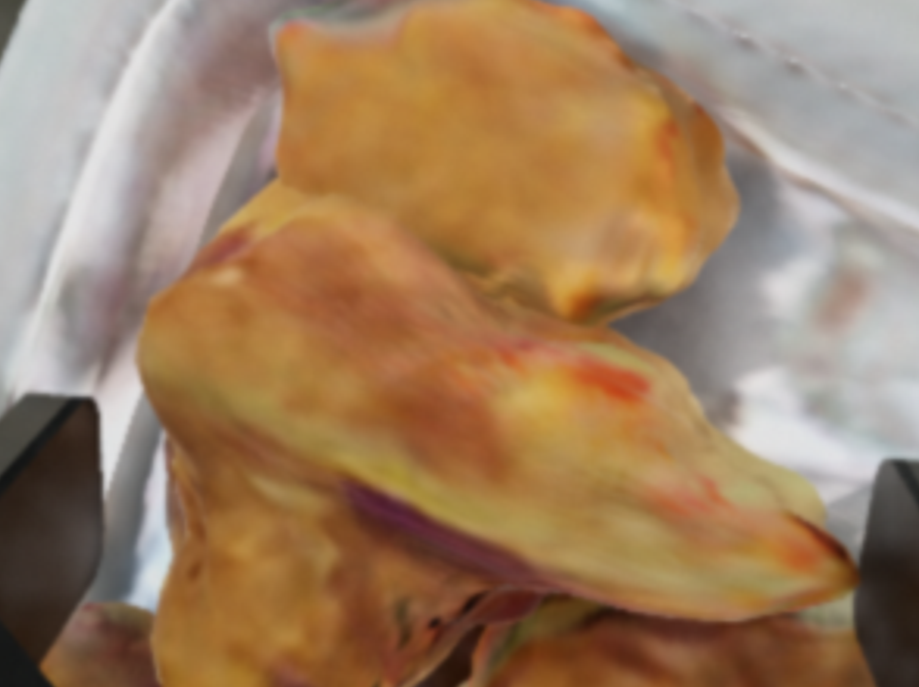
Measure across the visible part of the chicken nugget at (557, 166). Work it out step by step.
Physical span ≈ 5.5 cm
Opposite edges: (284, 15), (711, 252)
Span in pixels = √((711 - 284)² + (252 - 15)²) = 488 px
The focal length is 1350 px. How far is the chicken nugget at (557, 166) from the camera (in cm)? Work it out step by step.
Depth = focal length × physical span / span in pixels = 1350 × 5.5 / 488 = 15.2 cm
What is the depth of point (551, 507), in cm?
13.0
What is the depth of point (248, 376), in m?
0.130
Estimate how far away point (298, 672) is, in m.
0.152
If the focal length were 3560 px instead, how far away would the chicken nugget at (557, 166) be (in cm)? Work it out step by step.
Depth = focal length × physical span / span in pixels = 3560 × 5.5 / 488 = 40.1 cm
